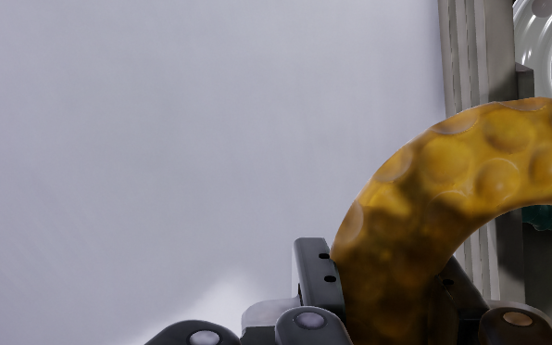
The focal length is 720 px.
Would pixel [41, 235] be more than 30 in from the camera in this shot? No
Would pixel [409, 254] be more than 3 in from the camera in this shot? Yes
Would pixel [231, 209] be more than 20 in from the camera in this shot? No
